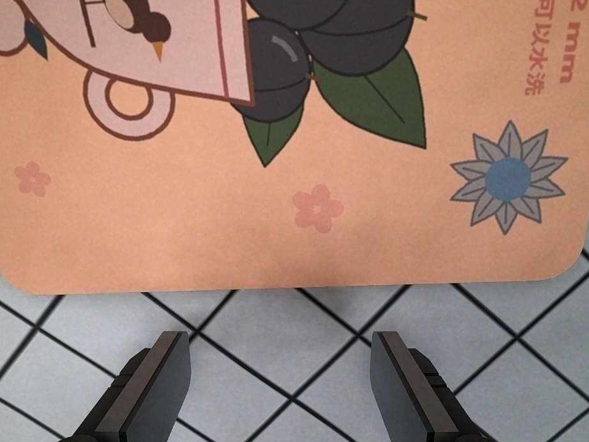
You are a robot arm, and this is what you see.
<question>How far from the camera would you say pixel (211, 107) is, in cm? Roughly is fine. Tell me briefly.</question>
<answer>From the viewpoint of this photo, pixel (211, 107) is 9cm away.</answer>
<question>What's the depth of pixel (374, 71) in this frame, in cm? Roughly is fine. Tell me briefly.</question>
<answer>Looking through the camera, pixel (374, 71) is about 9cm away.</answer>
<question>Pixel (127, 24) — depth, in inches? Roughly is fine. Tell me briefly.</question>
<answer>Looking through the camera, pixel (127, 24) is about 3in away.</answer>
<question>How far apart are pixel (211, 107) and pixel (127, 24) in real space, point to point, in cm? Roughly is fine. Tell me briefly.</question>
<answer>The 3D distance between pixel (211, 107) and pixel (127, 24) comes to 3cm.</answer>
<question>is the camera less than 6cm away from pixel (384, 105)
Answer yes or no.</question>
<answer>no</answer>
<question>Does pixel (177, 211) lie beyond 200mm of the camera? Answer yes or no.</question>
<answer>no</answer>
